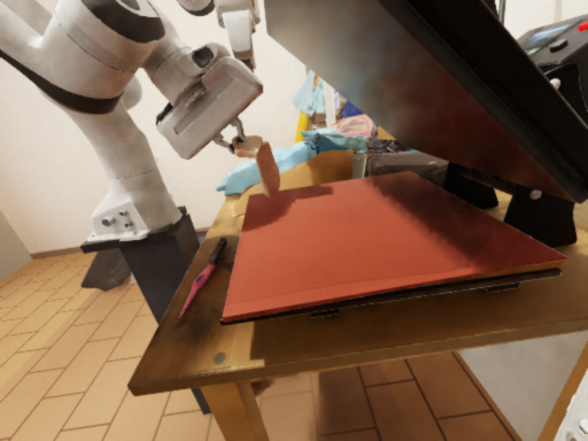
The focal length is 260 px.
Q1. Compute the depth of the light blue cloth at (338, 140) in camera coordinates.
A1. 31.1 in

Q2. Tell me the distance from the viewpoint to the folded cloth at (272, 182).
A2. 19.7 in

Q3. Give the 3D distance separating the light blue cloth at (338, 140) and the folded cloth at (272, 182).
A3. 15.0 in

Q4. Tell me how far into the scene the spot at (124, 306) sits, measured from the camera.
A4. 62.0 in

Q5. Identify the one closer to the camera: the brush at (218, 252) or the spot at (102, 308).
A5. the brush at (218, 252)

Q6. camera distance: the spot at (203, 140) less than the spot at (115, 209)? (yes/no)
A6. yes

